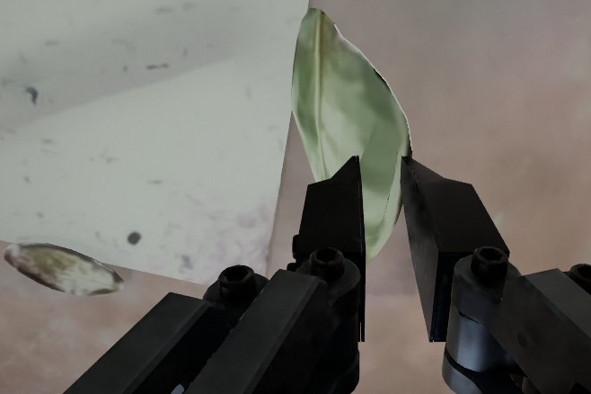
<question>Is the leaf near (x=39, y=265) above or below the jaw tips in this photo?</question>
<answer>In the photo, the leaf near (x=39, y=265) is below the jaw tips.</answer>
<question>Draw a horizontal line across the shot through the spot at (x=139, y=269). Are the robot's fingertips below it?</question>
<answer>No.</answer>
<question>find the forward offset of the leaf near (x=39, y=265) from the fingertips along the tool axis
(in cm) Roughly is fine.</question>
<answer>Looks like 7 centimeters.</answer>
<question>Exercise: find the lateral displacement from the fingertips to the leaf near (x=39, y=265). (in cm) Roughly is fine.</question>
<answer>Maybe 18 centimeters to the left.</answer>
